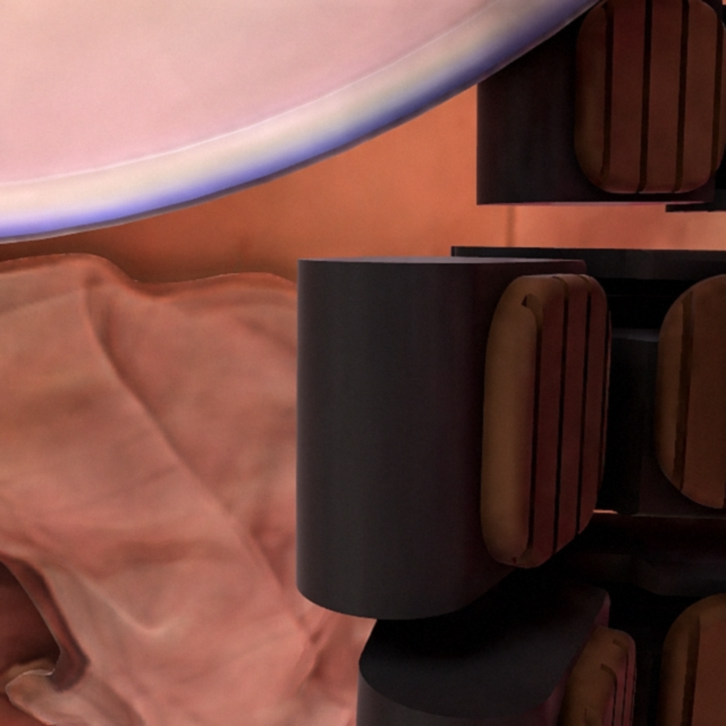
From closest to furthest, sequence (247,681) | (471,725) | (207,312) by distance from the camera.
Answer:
(471,725) → (207,312) → (247,681)

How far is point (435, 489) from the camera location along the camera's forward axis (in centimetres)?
4.7

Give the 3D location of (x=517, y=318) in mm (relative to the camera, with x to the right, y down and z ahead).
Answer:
(9, -2, 48)

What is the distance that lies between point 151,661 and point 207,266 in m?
0.110

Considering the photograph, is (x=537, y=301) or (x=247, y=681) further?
(x=247, y=681)

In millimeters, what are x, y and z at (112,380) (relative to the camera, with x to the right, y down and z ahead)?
(-62, 4, 217)

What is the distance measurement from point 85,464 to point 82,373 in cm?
2.3

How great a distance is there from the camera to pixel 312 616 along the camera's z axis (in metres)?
0.267

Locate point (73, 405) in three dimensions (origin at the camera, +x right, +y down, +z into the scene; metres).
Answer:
(-0.071, 0.010, 0.215)

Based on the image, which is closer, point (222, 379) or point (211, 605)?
point (222, 379)

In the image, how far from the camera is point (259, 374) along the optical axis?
223 mm

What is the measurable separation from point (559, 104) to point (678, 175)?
14 mm

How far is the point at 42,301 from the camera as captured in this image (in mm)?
214

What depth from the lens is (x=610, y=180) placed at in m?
0.080

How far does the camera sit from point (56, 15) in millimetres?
87

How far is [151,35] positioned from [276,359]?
14.5 centimetres

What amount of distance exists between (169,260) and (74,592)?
0.326 feet

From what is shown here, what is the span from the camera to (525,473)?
0.049 metres

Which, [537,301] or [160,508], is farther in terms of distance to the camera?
[160,508]

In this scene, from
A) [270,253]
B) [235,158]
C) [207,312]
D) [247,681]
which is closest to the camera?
[235,158]

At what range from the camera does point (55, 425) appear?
0.701ft

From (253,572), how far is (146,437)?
0.182 feet

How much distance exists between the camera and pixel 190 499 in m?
0.225
